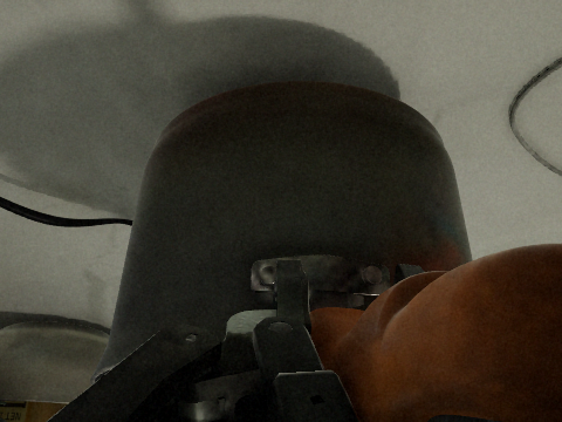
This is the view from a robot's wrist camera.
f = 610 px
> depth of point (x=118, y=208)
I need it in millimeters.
468 millimetres
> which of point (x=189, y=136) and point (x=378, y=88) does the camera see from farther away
point (x=378, y=88)
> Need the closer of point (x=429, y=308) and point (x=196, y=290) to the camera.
point (x=429, y=308)
